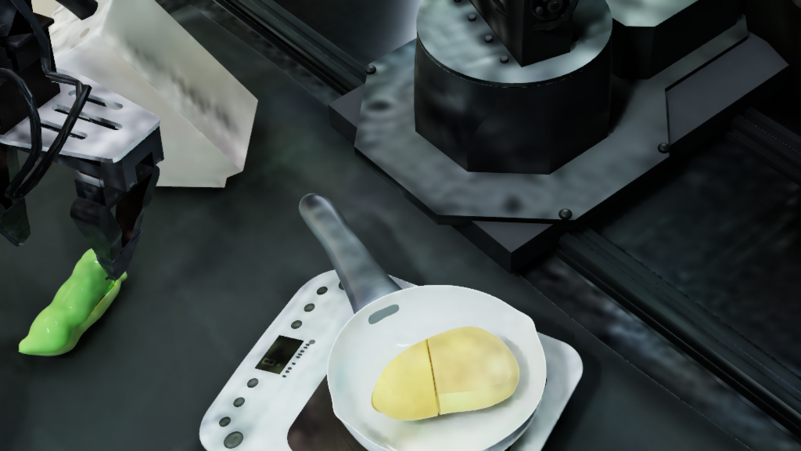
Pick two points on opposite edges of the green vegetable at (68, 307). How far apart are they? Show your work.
True span ≈ 2.9 cm
Endpoints: (54, 297), (91, 325)
Span in pixels = √((91 - 54)² + (325 - 297)²) = 46 px
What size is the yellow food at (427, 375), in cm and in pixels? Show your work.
True span ≈ 7.7 cm
Endpoints: (375, 384), (516, 360)
Span in pixels = √((516 - 375)² + (384 - 360)²) = 143 px
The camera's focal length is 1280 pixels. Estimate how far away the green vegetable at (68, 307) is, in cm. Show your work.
Distance = focal length · true span / span in pixels = 1280 · 2.9 / 46 = 80.7 cm
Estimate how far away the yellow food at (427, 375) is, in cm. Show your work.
Distance = focal length · true span / span in pixels = 1280 · 7.7 / 143 = 68.9 cm
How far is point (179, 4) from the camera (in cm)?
102.0
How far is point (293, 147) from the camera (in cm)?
89.7
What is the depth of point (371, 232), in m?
0.838
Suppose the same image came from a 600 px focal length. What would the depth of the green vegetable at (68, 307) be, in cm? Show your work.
Distance = focal length · true span / span in pixels = 600 · 2.9 / 46 = 37.8 cm
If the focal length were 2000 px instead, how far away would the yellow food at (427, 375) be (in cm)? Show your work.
Distance = focal length · true span / span in pixels = 2000 · 7.7 / 143 = 107.7 cm
